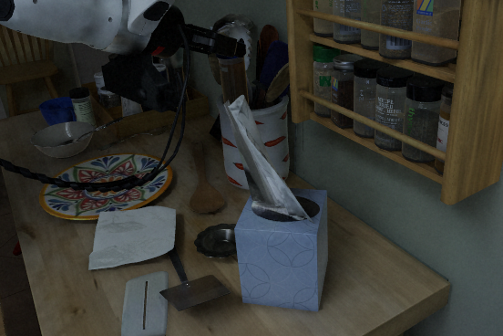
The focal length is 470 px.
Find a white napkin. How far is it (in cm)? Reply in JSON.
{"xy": [111, 234], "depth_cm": 82.2}
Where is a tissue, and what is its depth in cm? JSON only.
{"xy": [255, 155], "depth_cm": 62.7}
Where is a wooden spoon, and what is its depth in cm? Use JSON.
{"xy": [205, 196], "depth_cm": 93.9}
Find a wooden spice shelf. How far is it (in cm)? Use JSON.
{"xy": [483, 131], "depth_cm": 52.1}
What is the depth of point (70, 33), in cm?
53.5
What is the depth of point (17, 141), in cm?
123.3
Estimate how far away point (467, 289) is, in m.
0.688
